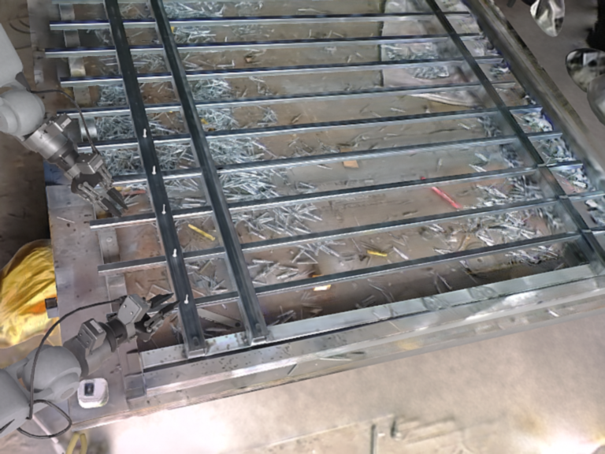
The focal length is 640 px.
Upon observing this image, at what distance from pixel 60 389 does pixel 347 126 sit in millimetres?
1139

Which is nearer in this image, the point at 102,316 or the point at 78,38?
the point at 102,316

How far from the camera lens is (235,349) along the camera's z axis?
1427mm

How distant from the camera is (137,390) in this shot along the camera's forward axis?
4.496ft

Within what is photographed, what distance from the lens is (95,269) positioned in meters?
1.519

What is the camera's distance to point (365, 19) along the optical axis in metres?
2.263

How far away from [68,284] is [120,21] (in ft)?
2.935

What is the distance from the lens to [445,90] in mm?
2112

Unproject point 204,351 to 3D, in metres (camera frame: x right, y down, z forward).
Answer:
(-0.215, 0.273, 1.400)

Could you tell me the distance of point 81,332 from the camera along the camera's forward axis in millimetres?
1132

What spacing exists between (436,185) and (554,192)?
366 millimetres

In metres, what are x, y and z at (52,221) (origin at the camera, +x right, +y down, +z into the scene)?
(-0.617, -0.015, 1.574)

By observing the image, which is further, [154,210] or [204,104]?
[204,104]

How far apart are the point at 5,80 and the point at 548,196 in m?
1.494

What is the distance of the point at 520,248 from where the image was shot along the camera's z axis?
175.5cm

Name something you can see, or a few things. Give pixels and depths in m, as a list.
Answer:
- silver metal beam (364, 316): 1.547 m
- white rounded box (90, 392): 1.307 m
- flat grey steel strip (201, 311): 1.511 m

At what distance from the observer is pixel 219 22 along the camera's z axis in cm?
207.8

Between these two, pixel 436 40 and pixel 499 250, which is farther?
pixel 436 40
